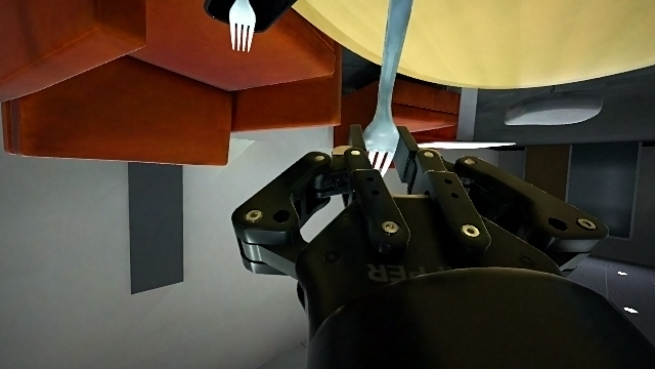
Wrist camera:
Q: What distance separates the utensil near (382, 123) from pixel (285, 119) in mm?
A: 1050mm
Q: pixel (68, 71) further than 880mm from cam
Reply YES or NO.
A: NO
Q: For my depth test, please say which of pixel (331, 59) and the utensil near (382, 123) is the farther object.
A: pixel (331, 59)
